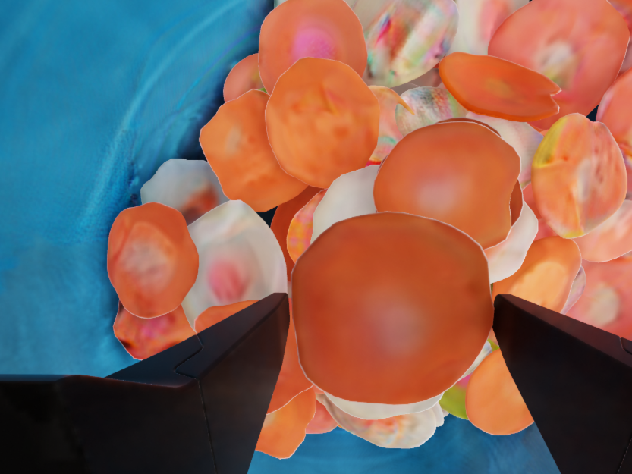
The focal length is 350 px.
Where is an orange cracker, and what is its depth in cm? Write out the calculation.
Pixel: (147, 243)
Edges: (130, 207), (172, 310)
Size in pixels = √((172 - 130)² + (310 - 207)²) = 111 px
True size ≈ 6.2 cm
Depth = focal length × true size / size in pixels = 350 × 6.2 / 111 = 19.5 cm
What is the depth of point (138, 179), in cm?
21.5
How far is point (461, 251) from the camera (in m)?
0.10
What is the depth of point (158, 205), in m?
0.19
